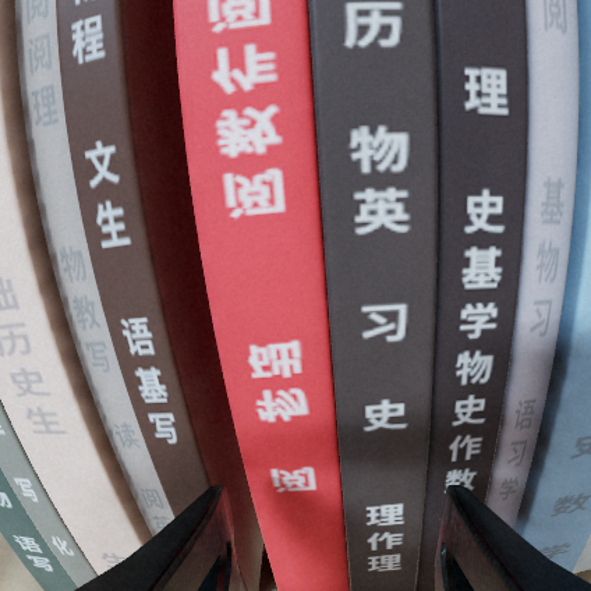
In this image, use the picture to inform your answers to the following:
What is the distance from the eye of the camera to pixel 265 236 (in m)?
0.090

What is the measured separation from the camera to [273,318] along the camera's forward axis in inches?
3.81

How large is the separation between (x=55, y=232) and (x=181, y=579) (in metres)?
0.071

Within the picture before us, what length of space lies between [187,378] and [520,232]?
77mm

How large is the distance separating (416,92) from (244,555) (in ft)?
0.442

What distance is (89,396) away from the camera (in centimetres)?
10.4

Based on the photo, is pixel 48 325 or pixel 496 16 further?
pixel 48 325

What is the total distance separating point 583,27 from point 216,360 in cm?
12.0

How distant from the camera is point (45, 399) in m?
0.098

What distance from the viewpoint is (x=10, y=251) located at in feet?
0.279

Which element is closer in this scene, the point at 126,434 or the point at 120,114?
the point at 120,114

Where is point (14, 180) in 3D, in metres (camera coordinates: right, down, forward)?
(-0.056, -0.024, 0.080)

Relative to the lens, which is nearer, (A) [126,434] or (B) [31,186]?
(B) [31,186]

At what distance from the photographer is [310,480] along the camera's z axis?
0.372 feet

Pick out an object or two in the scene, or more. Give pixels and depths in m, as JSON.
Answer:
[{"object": "book", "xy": [388, 117], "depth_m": 0.079}]

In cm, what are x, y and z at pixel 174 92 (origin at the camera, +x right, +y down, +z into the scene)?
(-2.9, -4.8, 10.2)

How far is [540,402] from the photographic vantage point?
0.099 metres

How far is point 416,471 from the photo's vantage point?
4.25 inches
